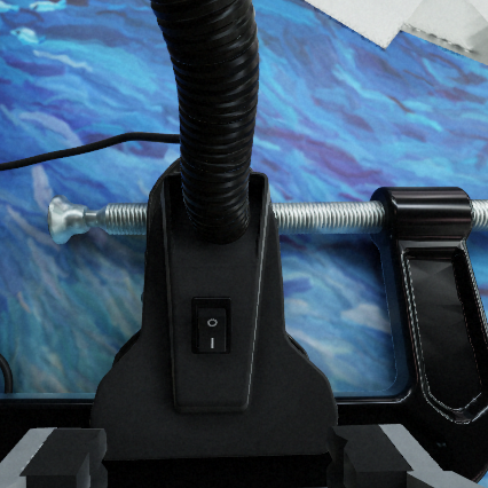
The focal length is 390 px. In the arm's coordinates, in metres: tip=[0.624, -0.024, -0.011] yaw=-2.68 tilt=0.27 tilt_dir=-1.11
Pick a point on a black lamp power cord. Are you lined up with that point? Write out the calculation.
Black lamp power cord: at (44, 157)
Spot straight below the gripper: (216, 399)
Offset right in the image ≈ -0.080 m
Offset up in the image ≈ 0.102 m
Image right, in the arm's axes = (cos(yaw), sin(yaw)) = (cos(-2.68), sin(-2.68)) = (-0.895, -0.445)
Image up, in the arm's axes = (-sin(yaw), cos(yaw)) = (0.445, -0.895)
Move = offset right × image right + offset up × image up = -0.080 × (-0.895, -0.445) + 0.102 × (0.445, -0.895) = (0.117, -0.056) m
Goal = tip + move = (0.624, -0.024) + (0.117, -0.056) = (0.741, -0.080) m
Distance to move = √(0.117² + (-0.056)²) = 0.130 m
Lined up (within 0.02 m)? 0.130 ≥ 0.02, so no
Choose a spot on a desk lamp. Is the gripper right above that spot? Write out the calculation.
Desk lamp: at (203, 312)
Spot straight below the gripper: (216, 399)
Offset right in the image ≈ -0.004 m
Offset up in the image ≈ 0.030 m
Image right, in the arm's axes = (cos(yaw), sin(yaw)) = (cos(-2.68), sin(-2.68)) = (-0.895, -0.445)
Image up, in the arm's axes = (-sin(yaw), cos(yaw)) = (0.445, -0.895)
Move = offset right × image right + offset up × image up = -0.004 × (-0.895, -0.445) + 0.030 × (0.445, -0.895) = (0.017, -0.025) m
Goal = tip + move = (0.624, -0.024) + (0.017, -0.025) = (0.641, -0.049) m
Distance to move = √(0.017² + (-0.025)²) = 0.030 m
Lined up (within 0.02 m)? 0.030 ≥ 0.02, so no
